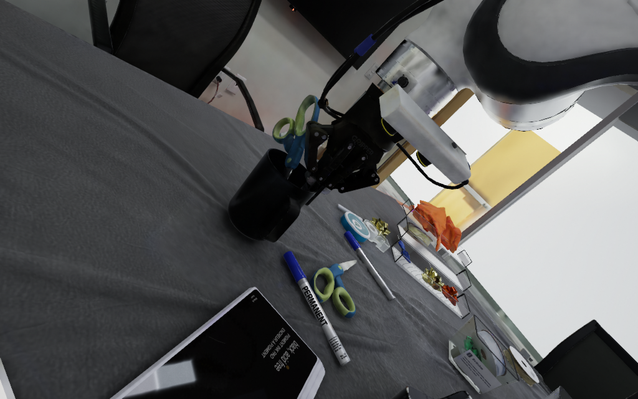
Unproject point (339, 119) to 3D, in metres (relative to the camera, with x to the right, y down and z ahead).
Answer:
(0.026, -0.098, 0.407)

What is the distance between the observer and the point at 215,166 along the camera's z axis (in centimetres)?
53.7

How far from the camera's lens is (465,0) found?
328mm

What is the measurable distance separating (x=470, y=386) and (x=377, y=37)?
2.059 feet

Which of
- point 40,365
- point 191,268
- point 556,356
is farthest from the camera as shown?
point 556,356

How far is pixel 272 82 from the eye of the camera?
211.4 cm

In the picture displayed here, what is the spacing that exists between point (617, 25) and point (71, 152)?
0.473 metres

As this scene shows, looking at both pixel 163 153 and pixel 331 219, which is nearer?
pixel 163 153

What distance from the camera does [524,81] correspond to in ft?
0.791

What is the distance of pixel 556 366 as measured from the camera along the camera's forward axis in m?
1.498

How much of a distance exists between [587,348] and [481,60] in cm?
179.4

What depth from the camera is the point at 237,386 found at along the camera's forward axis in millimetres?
269

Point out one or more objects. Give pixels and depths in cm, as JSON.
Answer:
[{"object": "black mug", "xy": [265, 210], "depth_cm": 41.4}, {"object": "clear container", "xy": [472, 360], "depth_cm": 60.4}, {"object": "silver marker", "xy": [338, 349], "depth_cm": 40.5}, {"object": "orange cloth", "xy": [440, 216], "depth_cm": 95.2}, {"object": "small clear tape dispenser", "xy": [382, 240], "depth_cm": 81.3}, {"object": "clear divided tray", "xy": [450, 271], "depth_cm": 90.3}]

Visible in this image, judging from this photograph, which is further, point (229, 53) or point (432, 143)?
point (229, 53)

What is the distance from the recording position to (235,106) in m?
2.121

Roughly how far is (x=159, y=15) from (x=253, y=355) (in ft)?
3.988

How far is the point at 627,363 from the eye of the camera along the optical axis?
4.693ft

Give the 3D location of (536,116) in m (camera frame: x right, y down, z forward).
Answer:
(0.199, -0.076, 0.306)
